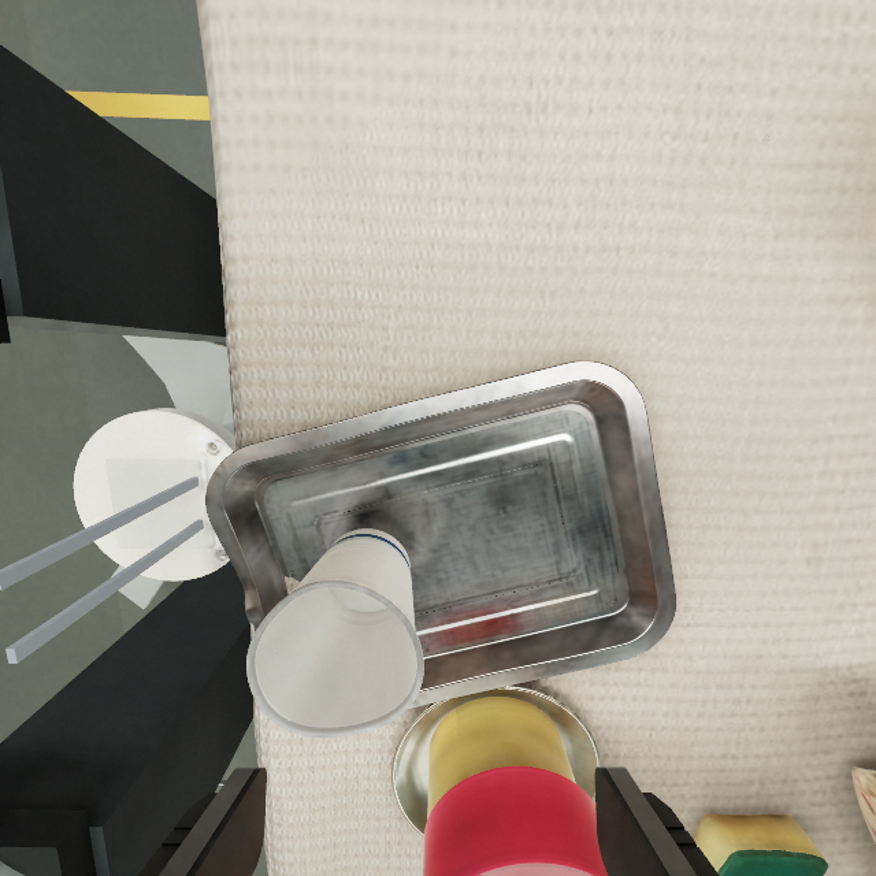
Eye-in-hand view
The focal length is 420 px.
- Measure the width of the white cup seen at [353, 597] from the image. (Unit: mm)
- It's about 70 millimeters across.
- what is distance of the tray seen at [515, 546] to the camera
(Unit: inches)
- 10.2 inches or so.
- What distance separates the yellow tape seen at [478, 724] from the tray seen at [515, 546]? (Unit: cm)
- Around 11.3 centimeters.
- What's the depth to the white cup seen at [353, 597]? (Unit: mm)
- I'd estimate 257 millimeters.
